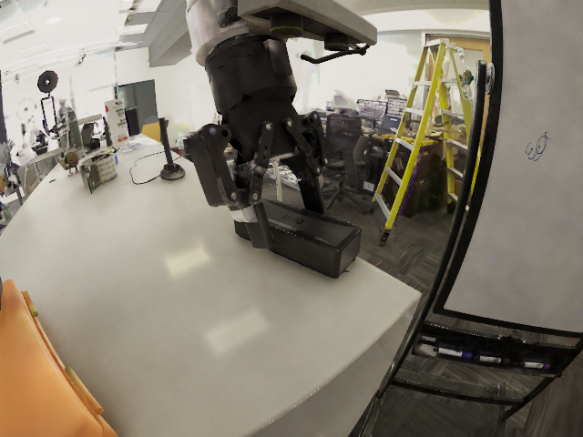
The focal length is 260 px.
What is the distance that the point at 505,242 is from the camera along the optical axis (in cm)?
45.3

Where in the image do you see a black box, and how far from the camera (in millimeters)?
(311, 229), 226 millimeters

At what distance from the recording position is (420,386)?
2.517 ft

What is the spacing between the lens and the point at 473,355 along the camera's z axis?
23.81 inches

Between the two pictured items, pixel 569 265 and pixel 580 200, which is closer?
pixel 580 200

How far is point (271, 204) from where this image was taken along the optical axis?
0.895ft

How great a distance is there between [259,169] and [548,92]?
57.1cm

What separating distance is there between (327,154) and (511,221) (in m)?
0.48

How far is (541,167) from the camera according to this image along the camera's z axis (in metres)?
0.35

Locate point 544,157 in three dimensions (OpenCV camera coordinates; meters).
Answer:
(0.513, -0.125, 0.340)

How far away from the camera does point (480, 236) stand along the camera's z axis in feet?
1.58

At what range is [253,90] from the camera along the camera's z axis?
0.18m

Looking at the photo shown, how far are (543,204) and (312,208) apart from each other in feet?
1.75

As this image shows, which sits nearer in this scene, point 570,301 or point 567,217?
point 567,217

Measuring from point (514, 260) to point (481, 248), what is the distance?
0.333 feet

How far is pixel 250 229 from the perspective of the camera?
0.21 m

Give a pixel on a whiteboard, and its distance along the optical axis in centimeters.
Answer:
(523,188), 39.0 centimeters

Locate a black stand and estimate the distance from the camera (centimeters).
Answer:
[168,167], 46.3 centimeters

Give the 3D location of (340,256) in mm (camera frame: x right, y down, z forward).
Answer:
(38, 29, 198)
